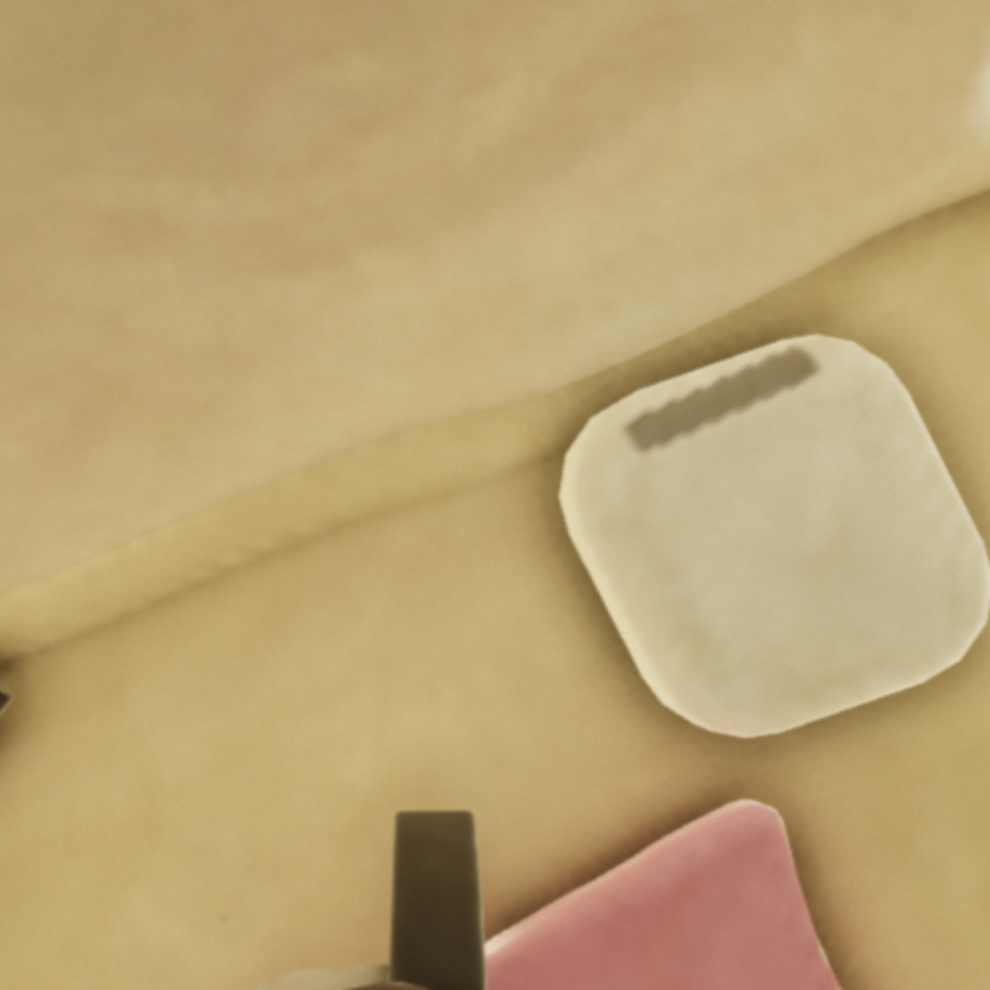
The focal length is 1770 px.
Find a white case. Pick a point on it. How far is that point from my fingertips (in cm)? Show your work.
Where the fingertips would meet: at (776, 889), depth ~ 16.7 cm
White case: at (804, 513), depth ~ 18.5 cm
Ahead = object depth - fingertip depth = 18.5 - 16.7 = 1.8 cm
Right of the fingertips ~ 0.7 cm
Down from the fingertips ~ -3.7 cm
Distance = sqrt(ahead**2 + right**2 + down**2) = sqrt(1.8**2 + 0.7**2 + (-3.7)**2) = 4.2 cm
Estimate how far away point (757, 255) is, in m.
0.192
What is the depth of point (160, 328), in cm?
16.0
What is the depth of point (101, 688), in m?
0.207
